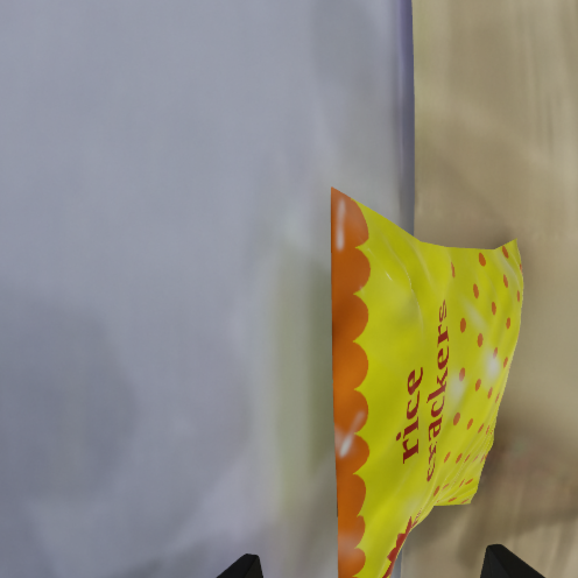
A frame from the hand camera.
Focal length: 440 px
- Work out how far the yellow snack bag at (414, 396) is from the camera's viewpoint. Report lengths in cm.
- approximately 10.9 centimeters
- Estimate depth: the surface at (420, 443). Report lengths in cm.
- approximately 11.1 centimeters
- The surface at (427, 436) is how far from the camera? Report lengths in cm.
- approximately 11.6 centimeters
- What depth does the camera see the surface at (356, 388) at? Report lengths in cm.
- approximately 9.8 centimeters
- Need the closer of the surface at (408, 519) and the surface at (457, 465) to the camera.
- the surface at (408, 519)
- Does the gap between the lens and the surface at (415, 353) exceed 5 centimeters?
- yes
